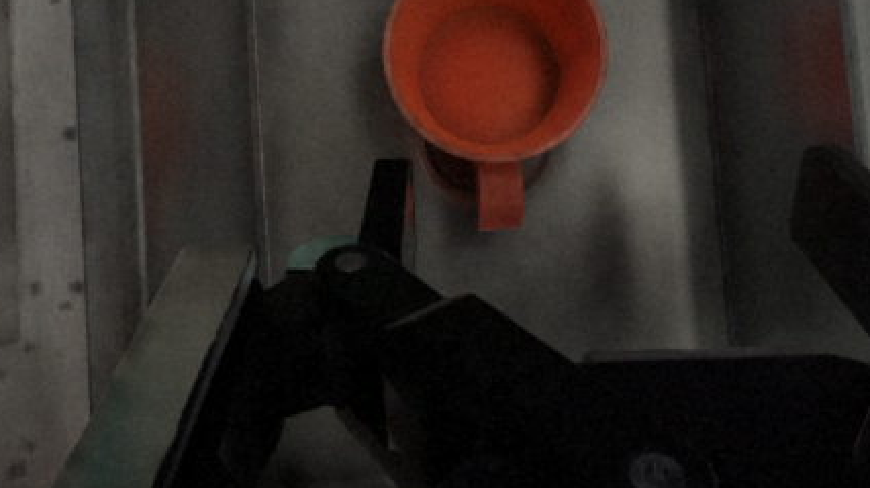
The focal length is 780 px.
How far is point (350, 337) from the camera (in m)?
0.114
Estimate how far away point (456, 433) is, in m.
0.101
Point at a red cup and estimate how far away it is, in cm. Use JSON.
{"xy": [485, 15], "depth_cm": 24.0}
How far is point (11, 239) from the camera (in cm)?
16.9
